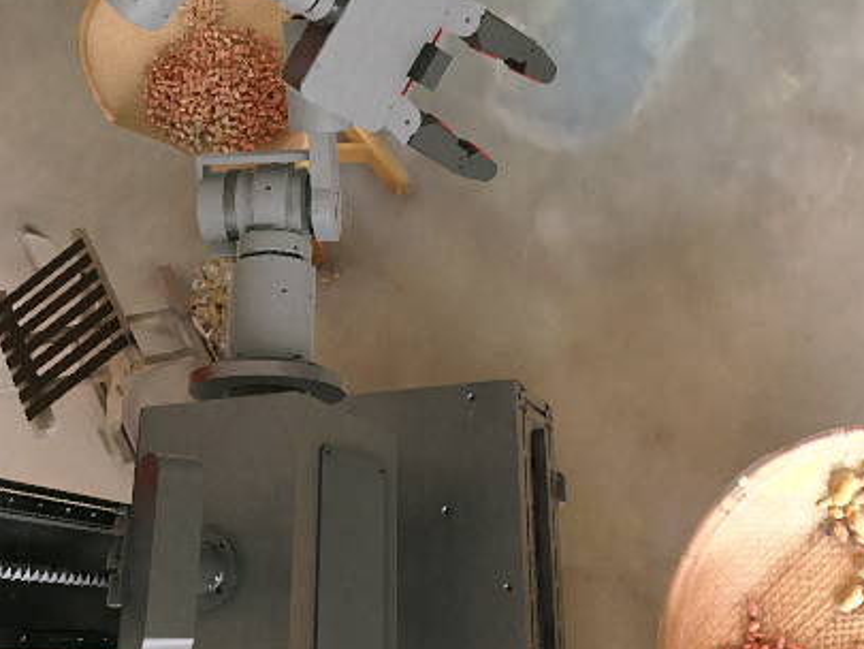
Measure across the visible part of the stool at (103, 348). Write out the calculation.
Actual size ≈ 37.6 cm
Opposite edges: (19, 391), (190, 305)
Apparent size = sqrt((190 - 19)^2 + (391 - 305)^2) = 191 px
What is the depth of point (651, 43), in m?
1.908
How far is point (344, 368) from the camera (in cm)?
191.6
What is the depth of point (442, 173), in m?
1.981
